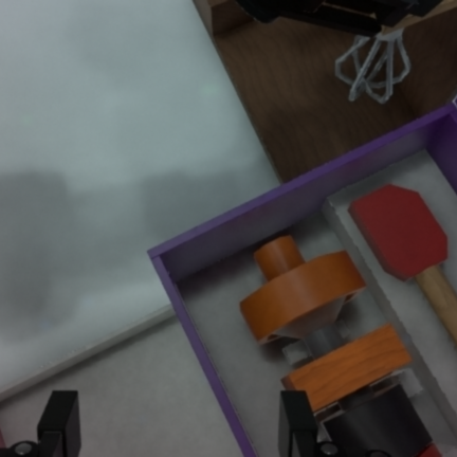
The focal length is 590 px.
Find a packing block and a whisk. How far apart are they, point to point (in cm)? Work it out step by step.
Packing block: at (341, 375), depth ≈ 22.0 cm
Whisk: at (354, 94), depth ≈ 30.0 cm
Gap across the image ≈ 12.6 cm
Depth gap = 30.0 - 22.0 = 8.0 cm
Total distance = √(gap across the image² + depth gap²) = √(12.6² + 8.0²) = 14.9 cm
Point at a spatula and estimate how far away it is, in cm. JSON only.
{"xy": [409, 220], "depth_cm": 25.2}
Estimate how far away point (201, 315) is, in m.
0.278
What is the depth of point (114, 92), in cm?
39.3
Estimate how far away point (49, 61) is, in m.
0.404
